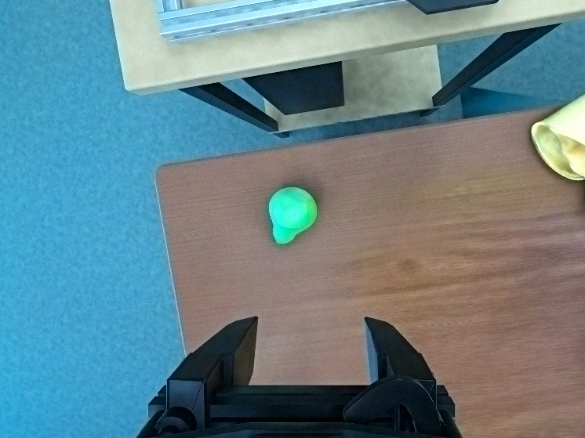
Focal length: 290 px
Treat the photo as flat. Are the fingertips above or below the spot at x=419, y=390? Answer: above
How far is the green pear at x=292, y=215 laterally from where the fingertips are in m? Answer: 0.021 left
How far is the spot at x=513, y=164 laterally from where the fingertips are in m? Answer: 0.172 right
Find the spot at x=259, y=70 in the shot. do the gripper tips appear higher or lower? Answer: lower
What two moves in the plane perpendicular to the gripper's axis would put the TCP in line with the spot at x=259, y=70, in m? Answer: 0.063 left, 0.194 up
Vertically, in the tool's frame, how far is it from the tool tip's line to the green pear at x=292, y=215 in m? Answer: 0.051 up
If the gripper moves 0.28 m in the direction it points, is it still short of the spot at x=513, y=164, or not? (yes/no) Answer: no
